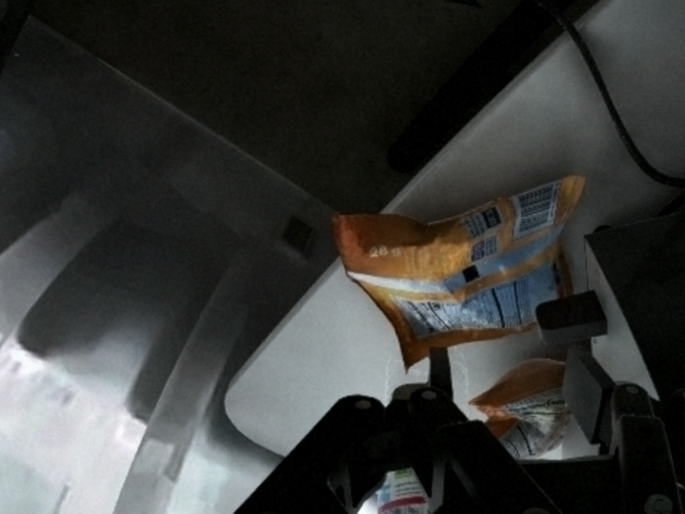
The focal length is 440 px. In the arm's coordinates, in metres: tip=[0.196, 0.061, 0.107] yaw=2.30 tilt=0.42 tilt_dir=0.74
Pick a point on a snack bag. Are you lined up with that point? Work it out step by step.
Snack bag: at (463, 277)
Going straight down, the gripper lands at: (484, 249)
Offset right in the image: about -0.011 m
Offset up in the image: about -0.020 m
Image right, in the arm's axes = (cos(yaw), sin(yaw)) = (cos(2.30), sin(2.30)) = (-0.666, 0.746)
Image up, in the arm's axes = (-sin(yaw), cos(yaw)) = (-0.746, -0.666)
Move = offset right * image right + offset up * image up = -0.011 * (-0.666, 0.746) + (-0.020) * (-0.746, -0.666) = (0.022, 0.005) m
New position = tip + move = (0.196, 0.061) + (0.022, 0.005) = (0.218, 0.066) m
Distance to move = sqrt(0.022^2 + 0.005^2) = 0.023 m
Lined up (within 0.02 m)? 0.023 >= 0.02, so no
